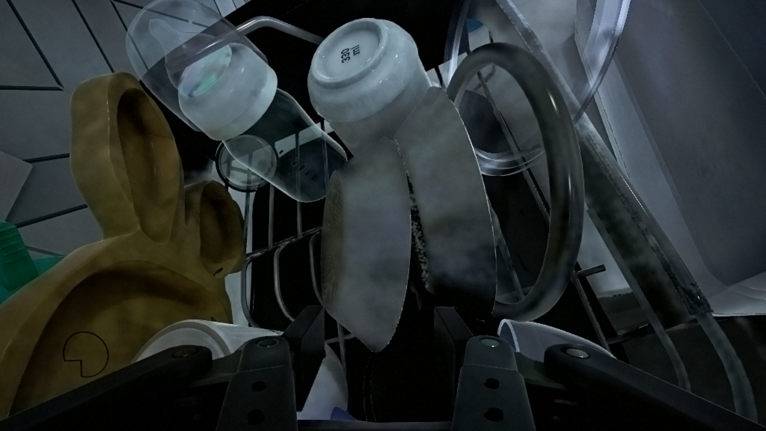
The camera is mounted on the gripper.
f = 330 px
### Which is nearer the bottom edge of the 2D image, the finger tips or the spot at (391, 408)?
the spot at (391, 408)

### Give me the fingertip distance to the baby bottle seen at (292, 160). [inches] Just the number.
5.9

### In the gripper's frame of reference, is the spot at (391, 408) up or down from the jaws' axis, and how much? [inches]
down 2.1

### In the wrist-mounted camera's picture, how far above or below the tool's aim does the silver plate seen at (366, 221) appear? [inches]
up 1.7

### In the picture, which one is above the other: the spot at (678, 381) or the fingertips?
the fingertips

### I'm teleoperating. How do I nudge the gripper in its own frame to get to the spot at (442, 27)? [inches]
right 2.0; up 7.8; forward 5.7

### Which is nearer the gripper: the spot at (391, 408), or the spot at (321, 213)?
spot at (391, 408)

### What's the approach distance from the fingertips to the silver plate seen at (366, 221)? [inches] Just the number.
1.1

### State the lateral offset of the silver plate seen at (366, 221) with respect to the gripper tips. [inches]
left 0.3

